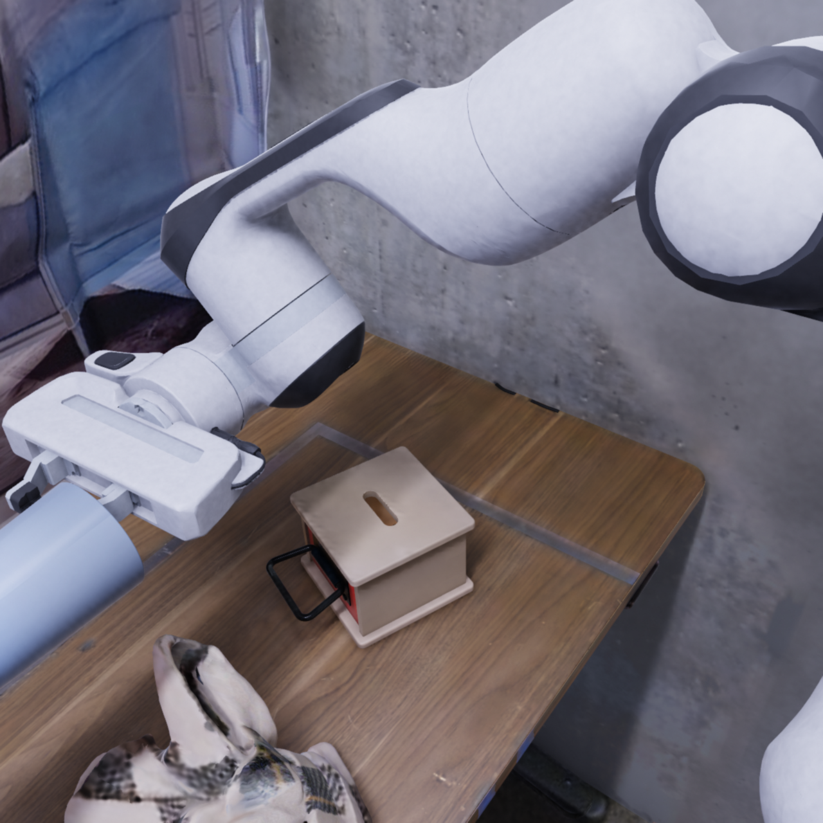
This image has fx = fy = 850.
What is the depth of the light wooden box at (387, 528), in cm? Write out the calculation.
Actual size: about 18.4 cm
Endpoints: (359, 464), (425, 615)
Apparent size = sqrt((425 - 359)^2 + (615 - 464)^2) = 165 px
Distance from the camera = focal length * actual size / apparent size = 850 * 18.4 / 165 = 94.8 cm
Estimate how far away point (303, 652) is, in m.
0.916
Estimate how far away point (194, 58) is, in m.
1.070
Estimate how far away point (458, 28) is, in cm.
101.5
